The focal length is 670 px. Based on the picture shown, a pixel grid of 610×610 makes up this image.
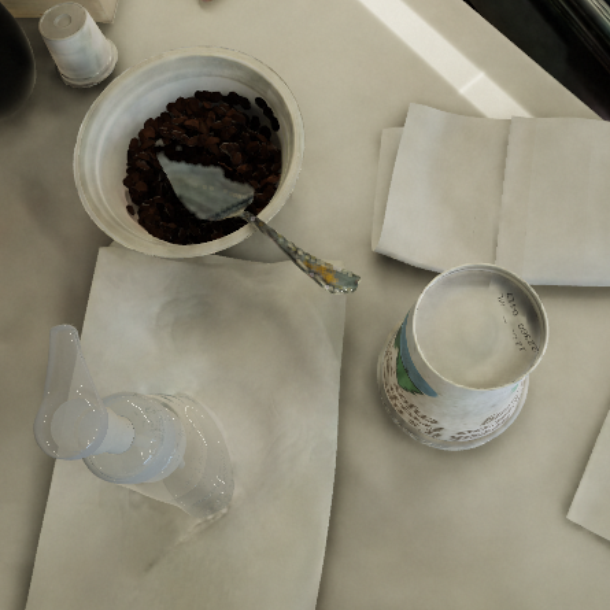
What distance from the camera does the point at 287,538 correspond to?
399 mm

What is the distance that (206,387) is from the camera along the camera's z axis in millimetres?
441

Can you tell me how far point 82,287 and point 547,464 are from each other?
0.33 metres

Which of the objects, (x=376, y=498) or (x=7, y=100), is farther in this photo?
(x=7, y=100)

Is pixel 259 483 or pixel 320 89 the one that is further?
pixel 320 89

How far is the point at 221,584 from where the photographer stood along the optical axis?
15.47 inches

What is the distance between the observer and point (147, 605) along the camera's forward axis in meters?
0.40

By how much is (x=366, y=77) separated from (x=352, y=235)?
12.7 centimetres

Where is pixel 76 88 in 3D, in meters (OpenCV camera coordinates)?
(-0.182, -0.172, 0.525)

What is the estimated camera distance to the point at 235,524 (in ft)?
1.34

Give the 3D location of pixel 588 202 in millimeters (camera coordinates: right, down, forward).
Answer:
(181, -66, 430)

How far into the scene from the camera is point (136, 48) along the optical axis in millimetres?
529

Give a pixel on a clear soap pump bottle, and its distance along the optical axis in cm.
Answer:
(203,474), 36.7 cm

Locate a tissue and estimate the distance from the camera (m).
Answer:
(535, 226), 0.435 m

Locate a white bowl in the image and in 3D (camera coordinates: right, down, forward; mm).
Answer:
(139, 96), at (-117, -147, 466)

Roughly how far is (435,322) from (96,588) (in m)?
0.27

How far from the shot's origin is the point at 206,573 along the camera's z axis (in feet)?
1.31

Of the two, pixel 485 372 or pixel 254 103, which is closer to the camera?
pixel 485 372

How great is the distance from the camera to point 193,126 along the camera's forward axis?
1.542 feet

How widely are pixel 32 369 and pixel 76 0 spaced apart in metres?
0.29
